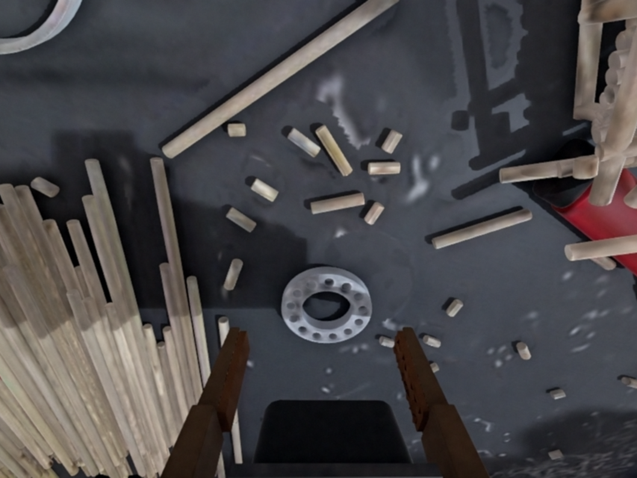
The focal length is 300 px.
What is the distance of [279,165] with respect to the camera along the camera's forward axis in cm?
11.6

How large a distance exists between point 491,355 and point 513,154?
11.5cm

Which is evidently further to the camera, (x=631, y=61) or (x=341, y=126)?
(x=341, y=126)

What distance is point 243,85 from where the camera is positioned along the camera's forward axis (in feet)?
0.334

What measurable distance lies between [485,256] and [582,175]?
5.9 cm

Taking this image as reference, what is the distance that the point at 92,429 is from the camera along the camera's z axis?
0.177m

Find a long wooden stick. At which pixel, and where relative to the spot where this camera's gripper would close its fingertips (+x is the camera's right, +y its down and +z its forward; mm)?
(219, 116), offset (-35, -85, -27)

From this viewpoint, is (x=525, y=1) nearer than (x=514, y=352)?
Yes

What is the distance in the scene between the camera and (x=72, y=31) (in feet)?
0.308

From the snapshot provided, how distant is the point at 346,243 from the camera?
0.133m

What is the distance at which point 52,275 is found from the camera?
133 millimetres

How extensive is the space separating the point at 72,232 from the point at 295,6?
12.1cm

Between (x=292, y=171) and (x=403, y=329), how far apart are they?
80 mm

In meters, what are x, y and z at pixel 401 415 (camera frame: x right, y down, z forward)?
(0.055, 0.117, 0.199)

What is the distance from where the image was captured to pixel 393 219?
0.419 feet

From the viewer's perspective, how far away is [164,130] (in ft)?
0.357

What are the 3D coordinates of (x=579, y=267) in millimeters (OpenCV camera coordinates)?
(122, 13, 141)

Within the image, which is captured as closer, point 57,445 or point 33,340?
point 33,340
